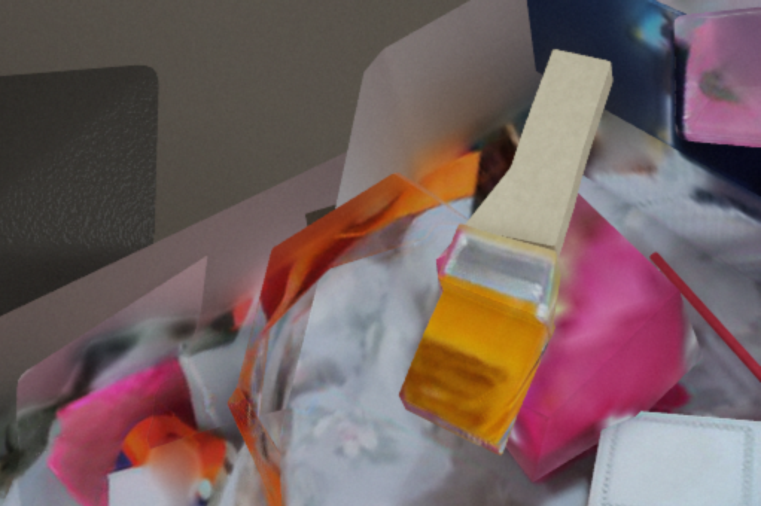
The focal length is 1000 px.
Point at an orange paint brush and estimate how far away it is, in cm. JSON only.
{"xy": [502, 265], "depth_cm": 34.1}
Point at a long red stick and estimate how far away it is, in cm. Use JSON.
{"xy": [693, 299], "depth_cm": 42.5}
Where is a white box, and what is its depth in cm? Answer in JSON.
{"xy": [676, 469], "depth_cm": 35.8}
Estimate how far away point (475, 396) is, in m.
0.345
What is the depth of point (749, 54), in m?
0.314
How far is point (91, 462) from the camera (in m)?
0.738
